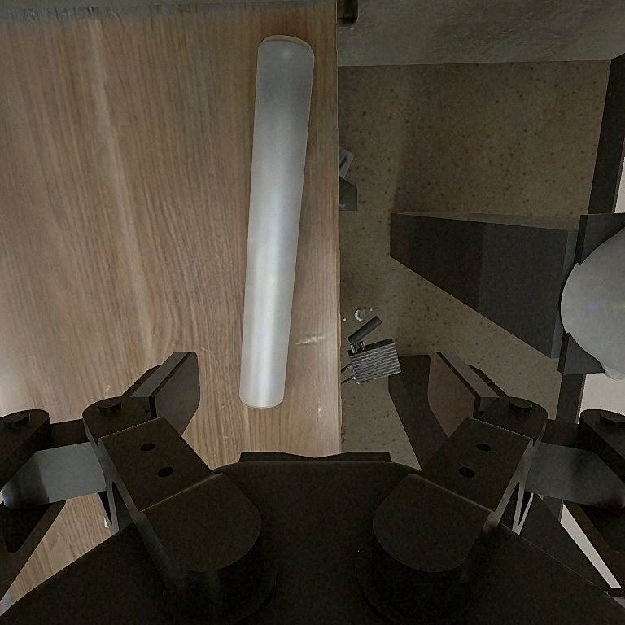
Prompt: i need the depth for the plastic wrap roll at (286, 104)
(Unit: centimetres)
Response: 30 centimetres

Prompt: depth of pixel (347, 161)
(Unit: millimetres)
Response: 1145 millimetres

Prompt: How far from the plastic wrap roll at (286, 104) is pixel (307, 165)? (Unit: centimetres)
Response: 6 centimetres

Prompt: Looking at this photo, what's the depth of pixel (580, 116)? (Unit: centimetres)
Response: 114 centimetres

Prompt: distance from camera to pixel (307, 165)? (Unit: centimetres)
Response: 36 centimetres

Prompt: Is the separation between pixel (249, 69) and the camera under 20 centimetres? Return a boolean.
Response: False

